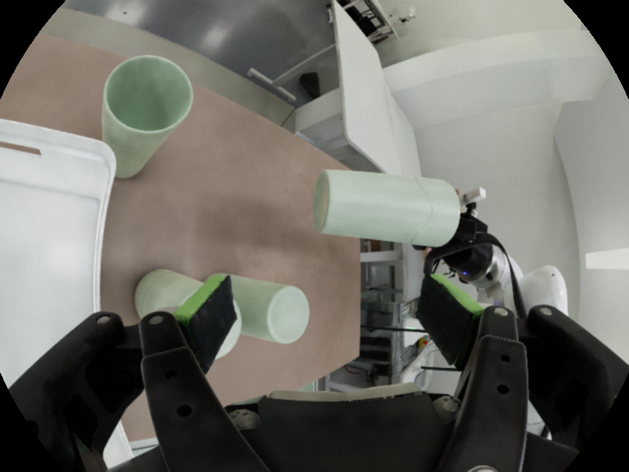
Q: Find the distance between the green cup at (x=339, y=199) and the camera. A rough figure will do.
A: about 21 centimeters
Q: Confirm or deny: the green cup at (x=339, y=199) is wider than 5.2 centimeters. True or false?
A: true
